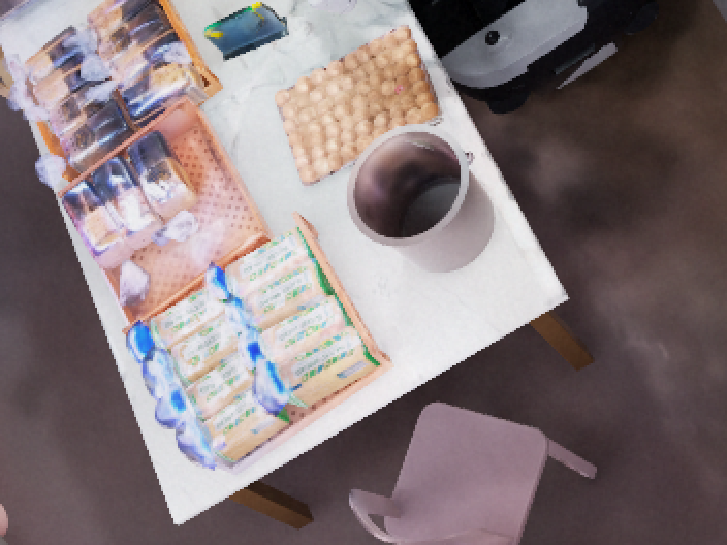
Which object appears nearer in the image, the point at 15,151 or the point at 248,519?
the point at 248,519

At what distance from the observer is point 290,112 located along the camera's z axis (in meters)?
4.497

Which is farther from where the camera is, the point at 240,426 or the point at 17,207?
the point at 17,207

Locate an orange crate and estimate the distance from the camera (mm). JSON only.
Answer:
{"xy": [217, 240], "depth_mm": 4485}

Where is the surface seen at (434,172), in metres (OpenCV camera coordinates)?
(0.190, -0.267, 4.230)

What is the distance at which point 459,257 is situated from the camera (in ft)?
13.404

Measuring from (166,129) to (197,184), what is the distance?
7.58 inches

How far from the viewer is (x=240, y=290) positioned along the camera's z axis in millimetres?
4270

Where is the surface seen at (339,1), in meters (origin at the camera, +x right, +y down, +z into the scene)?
(-0.061, -0.700, 4.089)

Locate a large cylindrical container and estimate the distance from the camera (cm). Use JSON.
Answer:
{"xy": [443, 197], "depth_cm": 424.6}

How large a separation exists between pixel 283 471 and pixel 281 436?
82.2cm

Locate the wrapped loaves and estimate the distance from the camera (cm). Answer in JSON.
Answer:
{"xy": [234, 422], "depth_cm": 413.5}

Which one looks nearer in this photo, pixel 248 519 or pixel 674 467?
pixel 674 467

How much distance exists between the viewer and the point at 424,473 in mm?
4288

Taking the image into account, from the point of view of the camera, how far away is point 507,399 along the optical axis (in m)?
4.736

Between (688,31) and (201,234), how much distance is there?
5.374 ft

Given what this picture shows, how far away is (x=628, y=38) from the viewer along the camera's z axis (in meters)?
4.981

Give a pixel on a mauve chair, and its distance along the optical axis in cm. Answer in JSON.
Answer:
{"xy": [471, 494], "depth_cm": 421.3}

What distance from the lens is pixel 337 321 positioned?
4118mm

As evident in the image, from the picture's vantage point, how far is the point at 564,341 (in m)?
4.465

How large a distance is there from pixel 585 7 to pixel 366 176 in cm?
103.6
